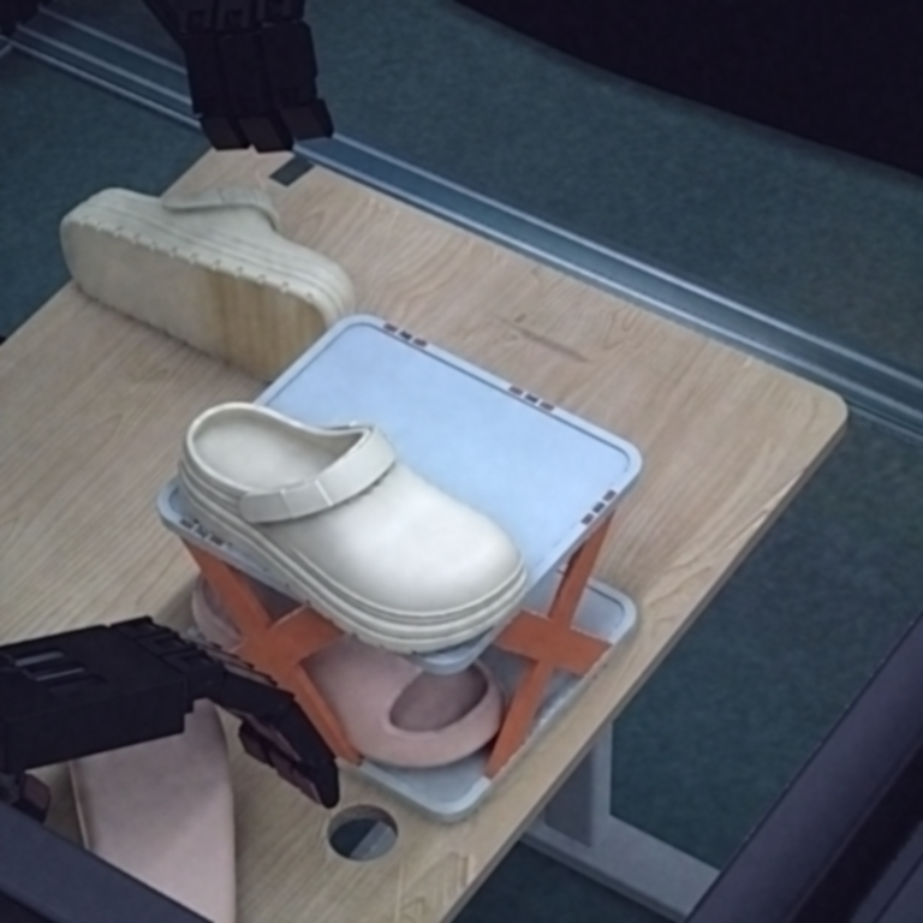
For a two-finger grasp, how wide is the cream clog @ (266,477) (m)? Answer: 0.1
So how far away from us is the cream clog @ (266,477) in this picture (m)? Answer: 2.3
